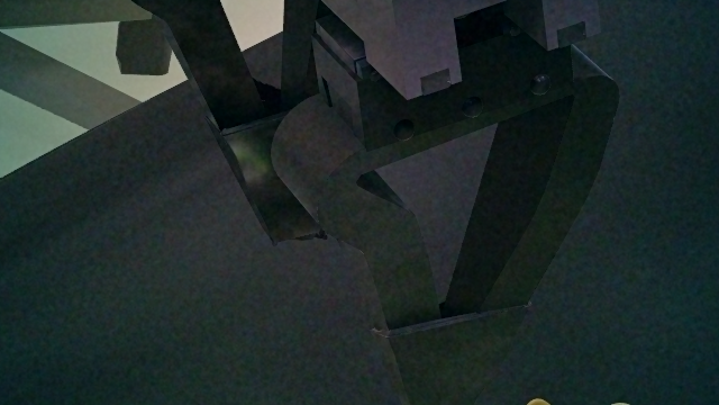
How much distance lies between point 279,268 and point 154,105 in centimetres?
9.8

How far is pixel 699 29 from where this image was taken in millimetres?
764

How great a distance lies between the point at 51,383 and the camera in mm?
598

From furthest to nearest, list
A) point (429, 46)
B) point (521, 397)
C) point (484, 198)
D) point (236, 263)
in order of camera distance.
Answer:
1. point (236, 263)
2. point (521, 397)
3. point (484, 198)
4. point (429, 46)

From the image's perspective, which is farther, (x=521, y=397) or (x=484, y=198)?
(x=521, y=397)

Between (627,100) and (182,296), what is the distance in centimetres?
15.9

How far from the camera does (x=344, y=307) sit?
0.63 metres

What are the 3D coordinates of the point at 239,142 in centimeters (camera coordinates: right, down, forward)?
(-2.3, -1.2, 50.2)

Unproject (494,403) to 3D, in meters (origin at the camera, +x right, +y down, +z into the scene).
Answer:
(0.031, 0.046, 0.590)

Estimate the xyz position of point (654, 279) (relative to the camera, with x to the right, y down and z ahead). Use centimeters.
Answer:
(7.4, 1.9, 63.8)

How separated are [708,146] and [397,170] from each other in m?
0.09

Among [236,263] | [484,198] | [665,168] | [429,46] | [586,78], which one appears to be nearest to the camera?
[429,46]

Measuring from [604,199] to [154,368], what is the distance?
0.14 m

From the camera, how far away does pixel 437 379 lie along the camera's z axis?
17.74 inches

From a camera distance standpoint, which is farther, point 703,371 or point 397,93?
point 703,371

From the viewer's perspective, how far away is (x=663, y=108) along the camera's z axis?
0.72m

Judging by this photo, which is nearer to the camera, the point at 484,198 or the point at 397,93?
the point at 397,93

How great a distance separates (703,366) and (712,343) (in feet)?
0.03

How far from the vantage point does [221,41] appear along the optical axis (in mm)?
493

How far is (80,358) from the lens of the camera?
1.992ft

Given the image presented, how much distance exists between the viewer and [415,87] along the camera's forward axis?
1.241ft

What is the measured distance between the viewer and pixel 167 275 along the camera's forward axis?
0.64 m
